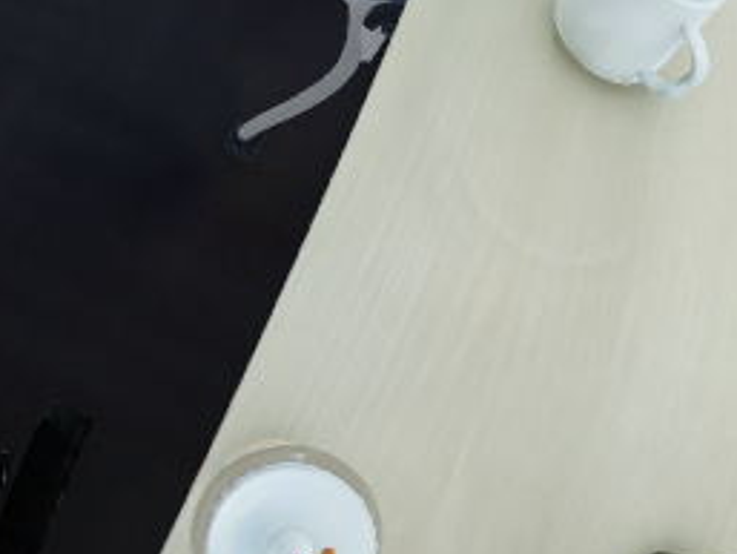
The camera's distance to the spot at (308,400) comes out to 0.30 m.
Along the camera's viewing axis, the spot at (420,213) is 0.33 m out.
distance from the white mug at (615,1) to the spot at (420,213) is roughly 0.16 m
